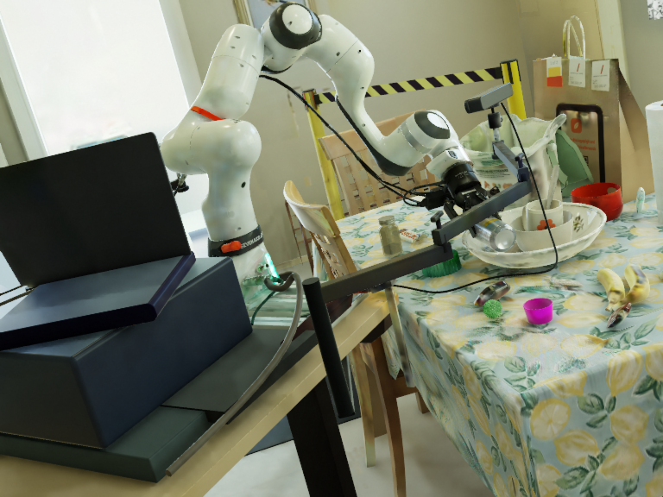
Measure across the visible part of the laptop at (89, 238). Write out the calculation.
Actual size ≈ 35.7 cm
Endpoints: (3, 256), (182, 220)
Size in the image = √((182 − 3)² + (256 − 220)²) = 183 px
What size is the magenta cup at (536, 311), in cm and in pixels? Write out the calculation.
Actual size ≈ 5.1 cm
Endpoints: (524, 312), (552, 310)
Size in the image = √((552 − 524)² + (312 − 310)²) = 28 px
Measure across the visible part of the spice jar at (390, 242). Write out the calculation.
Actual size ≈ 8.7 cm
Endpoints: (387, 225), (393, 256)
Size in the image = √((393 − 387)² + (256 − 225)²) = 32 px
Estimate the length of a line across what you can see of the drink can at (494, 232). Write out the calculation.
Actual size ≈ 6.6 cm
Endpoints: (487, 246), (502, 220)
Size in the image = √((502 − 487)² + (246 − 220)²) = 30 px
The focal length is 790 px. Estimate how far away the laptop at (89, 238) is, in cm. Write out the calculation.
Distance from the camera = focal length × actual size ÷ size in the image = 790 × 35.7 ÷ 183 = 154.1 cm
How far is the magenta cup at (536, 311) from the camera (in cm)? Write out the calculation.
Distance from the camera = focal length × actual size ÷ size in the image = 790 × 5.1 ÷ 28 = 143.9 cm
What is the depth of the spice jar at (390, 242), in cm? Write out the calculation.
Distance from the camera = focal length × actual size ÷ size in the image = 790 × 8.7 ÷ 32 = 214.8 cm
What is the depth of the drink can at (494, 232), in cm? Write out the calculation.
Distance from the camera = focal length × actual size ÷ size in the image = 790 × 6.6 ÷ 30 = 173.8 cm
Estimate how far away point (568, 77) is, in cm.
214.5
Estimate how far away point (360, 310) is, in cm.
167.0
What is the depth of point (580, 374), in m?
1.31
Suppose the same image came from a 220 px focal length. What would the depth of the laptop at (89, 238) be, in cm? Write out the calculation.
Distance from the camera = focal length × actual size ÷ size in the image = 220 × 35.7 ÷ 183 = 42.9 cm
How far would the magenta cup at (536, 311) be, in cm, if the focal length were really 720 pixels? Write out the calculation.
Distance from the camera = focal length × actual size ÷ size in the image = 720 × 5.1 ÷ 28 = 131.1 cm
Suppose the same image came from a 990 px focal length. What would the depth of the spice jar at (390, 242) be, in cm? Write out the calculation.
Distance from the camera = focal length × actual size ÷ size in the image = 990 × 8.7 ÷ 32 = 269.2 cm
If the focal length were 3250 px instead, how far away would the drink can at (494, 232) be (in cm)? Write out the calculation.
Distance from the camera = focal length × actual size ÷ size in the image = 3250 × 6.6 ÷ 30 = 715.0 cm
